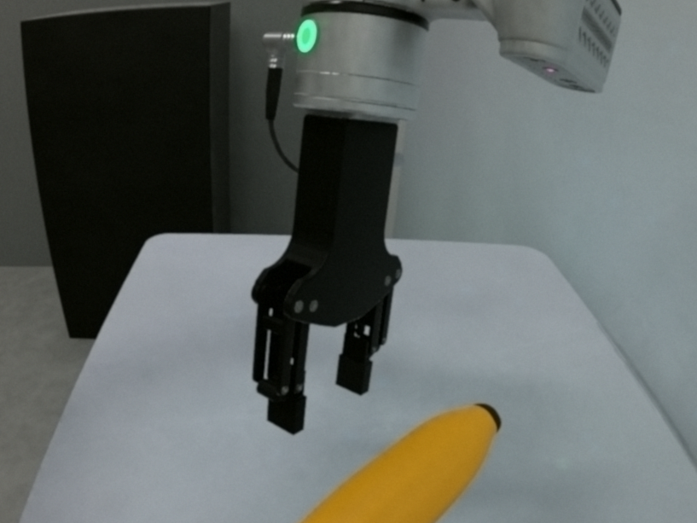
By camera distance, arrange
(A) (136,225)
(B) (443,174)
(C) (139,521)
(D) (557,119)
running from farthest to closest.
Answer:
(A) (136,225) > (B) (443,174) > (D) (557,119) > (C) (139,521)

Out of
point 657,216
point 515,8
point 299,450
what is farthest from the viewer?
point 657,216

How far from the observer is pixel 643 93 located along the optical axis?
1.815 ft

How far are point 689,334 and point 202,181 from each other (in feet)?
4.242

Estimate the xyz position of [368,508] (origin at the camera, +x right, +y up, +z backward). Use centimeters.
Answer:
(0.7, -8.4, -17.4)

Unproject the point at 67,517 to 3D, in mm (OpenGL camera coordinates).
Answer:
(-211, -187, -338)

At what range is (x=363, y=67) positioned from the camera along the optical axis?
21.1 centimetres

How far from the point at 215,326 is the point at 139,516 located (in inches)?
9.84

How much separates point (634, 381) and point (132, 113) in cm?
133.7

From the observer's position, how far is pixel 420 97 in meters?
1.716

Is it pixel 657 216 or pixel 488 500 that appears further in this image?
pixel 657 216

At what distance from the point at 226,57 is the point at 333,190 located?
1585 millimetres

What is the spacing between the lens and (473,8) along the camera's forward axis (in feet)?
0.641

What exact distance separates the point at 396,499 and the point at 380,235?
0.130 metres

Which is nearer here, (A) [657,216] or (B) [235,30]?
(A) [657,216]

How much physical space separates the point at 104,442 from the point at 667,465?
0.507m

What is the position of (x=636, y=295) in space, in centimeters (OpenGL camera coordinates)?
(33.2, -3.4, -56.9)

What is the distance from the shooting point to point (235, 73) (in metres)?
1.828

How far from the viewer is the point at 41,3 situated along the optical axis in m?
1.613

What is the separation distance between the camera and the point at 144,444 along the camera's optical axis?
0.414 m

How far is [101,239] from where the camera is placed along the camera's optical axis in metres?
1.536

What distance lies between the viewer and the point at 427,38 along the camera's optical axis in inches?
63.45

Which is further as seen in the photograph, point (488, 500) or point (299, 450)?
point (299, 450)
